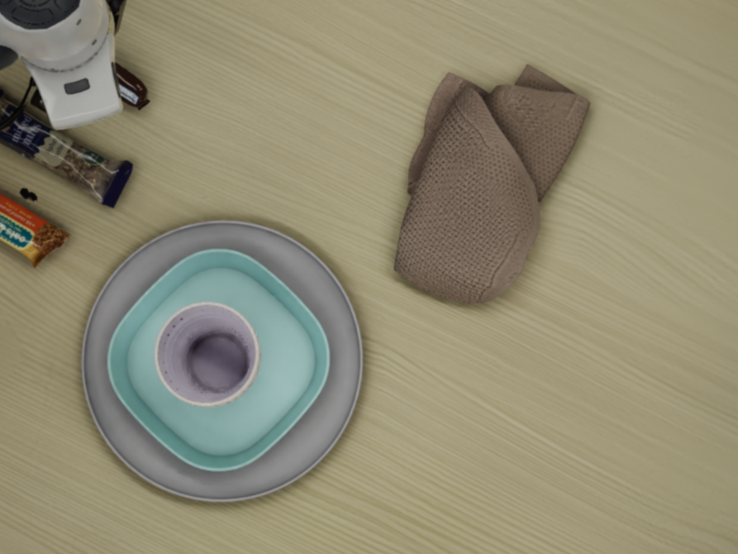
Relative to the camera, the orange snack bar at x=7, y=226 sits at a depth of 2.16 m.
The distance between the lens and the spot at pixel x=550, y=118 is 2.16 m.
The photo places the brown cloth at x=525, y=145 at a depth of 2.16 m.
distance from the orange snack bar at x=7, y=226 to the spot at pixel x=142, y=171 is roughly 0.14 m
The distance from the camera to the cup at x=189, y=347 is 2.13 m.
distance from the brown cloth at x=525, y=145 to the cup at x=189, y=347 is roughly 0.37 m
